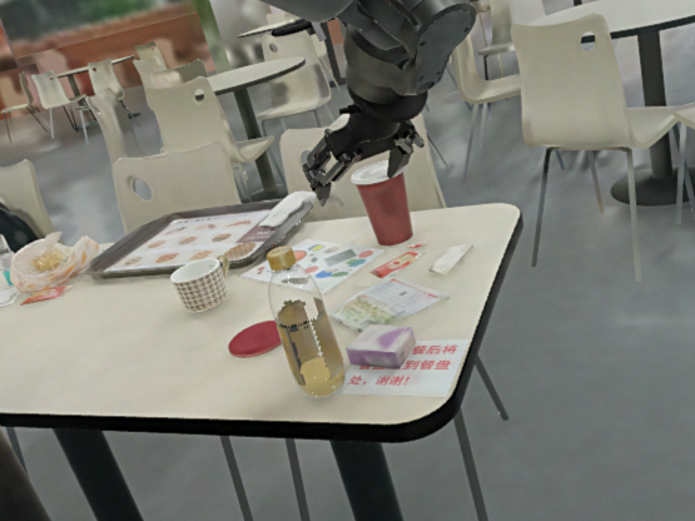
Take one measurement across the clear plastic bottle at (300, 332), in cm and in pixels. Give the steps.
Physical size ≈ 5.8 cm
Edge pixels: (280, 339), (330, 322)
Size in the image = √((330 − 280)² + (339 − 322)²) = 53 px
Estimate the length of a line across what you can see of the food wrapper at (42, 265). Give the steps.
Physical size ≈ 17.9 cm
Edge pixels: (11, 281), (93, 240)
Size in the image = √((93 − 11)² + (281 − 240)²) = 92 px
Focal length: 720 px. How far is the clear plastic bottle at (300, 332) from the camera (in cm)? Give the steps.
Distance from the camera = focal length × physical size / size in the image = 720 × 5.8 / 53 = 78.8 cm
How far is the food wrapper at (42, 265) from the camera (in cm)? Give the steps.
Distance from the camera = focal length × physical size / size in the image = 720 × 17.9 / 92 = 140.1 cm
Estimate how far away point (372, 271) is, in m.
1.104
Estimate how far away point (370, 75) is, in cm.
59.1
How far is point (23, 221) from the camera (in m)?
2.191
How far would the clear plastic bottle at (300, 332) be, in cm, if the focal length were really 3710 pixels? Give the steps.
Distance from the camera = focal length × physical size / size in the image = 3710 × 5.8 / 53 = 406.0 cm
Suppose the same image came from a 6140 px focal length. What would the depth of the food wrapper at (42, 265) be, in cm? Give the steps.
Distance from the camera = focal length × physical size / size in the image = 6140 × 17.9 / 92 = 1194.6 cm
